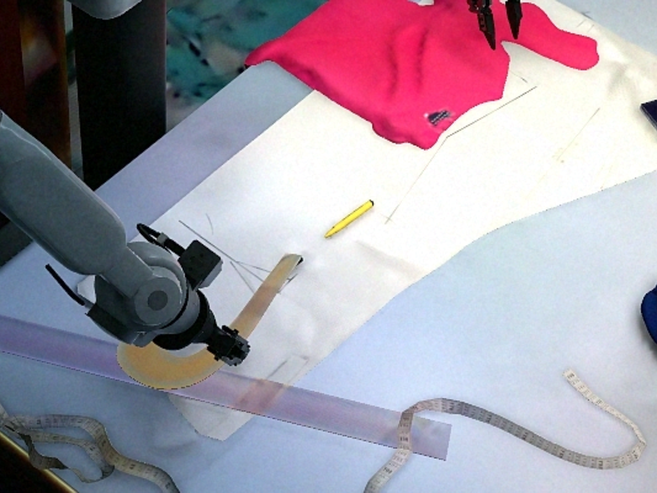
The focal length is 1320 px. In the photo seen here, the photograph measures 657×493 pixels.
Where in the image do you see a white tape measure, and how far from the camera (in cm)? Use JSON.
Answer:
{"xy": [587, 461], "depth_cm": 164.0}

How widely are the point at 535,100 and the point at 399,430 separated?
65.2 centimetres

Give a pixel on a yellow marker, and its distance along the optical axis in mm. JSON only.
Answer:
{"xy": [354, 216], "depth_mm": 1849}

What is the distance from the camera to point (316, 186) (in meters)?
1.889

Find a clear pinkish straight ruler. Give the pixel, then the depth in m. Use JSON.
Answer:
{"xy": [348, 422], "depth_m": 1.645}

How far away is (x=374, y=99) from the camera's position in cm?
199.5

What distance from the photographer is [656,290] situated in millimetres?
1810

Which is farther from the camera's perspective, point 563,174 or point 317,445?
point 563,174

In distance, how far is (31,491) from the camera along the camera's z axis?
1536 mm

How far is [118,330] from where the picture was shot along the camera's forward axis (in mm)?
1379

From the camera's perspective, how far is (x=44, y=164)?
1.262 metres

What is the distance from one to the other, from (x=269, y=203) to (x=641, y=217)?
1.773 feet

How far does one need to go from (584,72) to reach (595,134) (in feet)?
0.453

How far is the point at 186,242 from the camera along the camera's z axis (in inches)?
70.99

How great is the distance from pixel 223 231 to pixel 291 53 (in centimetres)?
36.0

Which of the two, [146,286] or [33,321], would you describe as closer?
[146,286]

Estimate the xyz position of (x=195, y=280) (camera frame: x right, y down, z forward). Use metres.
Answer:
(-0.148, 0.038, 1.466)

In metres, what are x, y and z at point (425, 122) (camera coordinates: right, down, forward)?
(0.146, -0.186, 1.980)

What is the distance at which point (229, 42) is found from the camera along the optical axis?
3.200 meters

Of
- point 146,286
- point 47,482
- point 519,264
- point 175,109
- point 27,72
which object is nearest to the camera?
point 146,286
